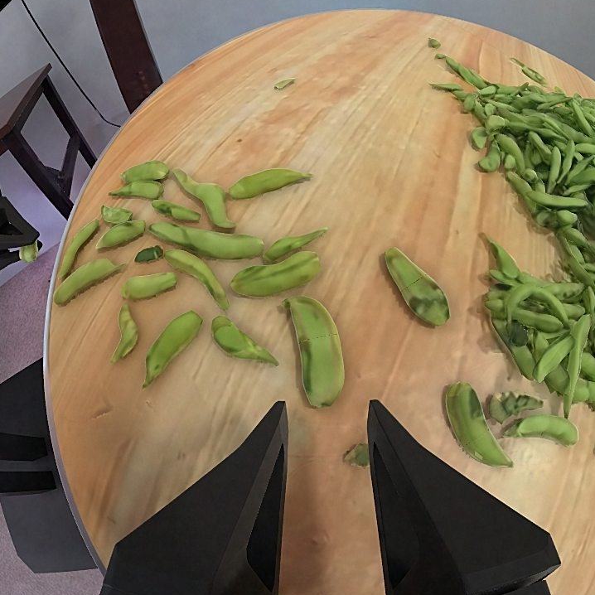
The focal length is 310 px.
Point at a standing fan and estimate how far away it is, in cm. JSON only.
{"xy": [130, 35], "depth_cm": 35.2}
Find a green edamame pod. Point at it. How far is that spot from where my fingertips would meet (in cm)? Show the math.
Where the fingertips would meet: at (327, 413), depth ≈ 10.9 cm
Green edamame pod: at (323, 352), depth ≈ 15.1 cm
Forward = object depth - fingertip depth = 15.1 - 10.9 = 4.2 cm
Right of the fingertips ≈ -0.2 cm
Down from the fingertips ≈ -1.8 cm
Distance = √(forward² + right² + down²) = √(4.2² + (-0.2)² + (-1.8)²) = 4.6 cm
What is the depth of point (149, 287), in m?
0.162
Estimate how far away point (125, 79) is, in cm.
44.2
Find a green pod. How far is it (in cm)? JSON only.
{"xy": [85, 276], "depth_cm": 16.1}
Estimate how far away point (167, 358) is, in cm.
15.1
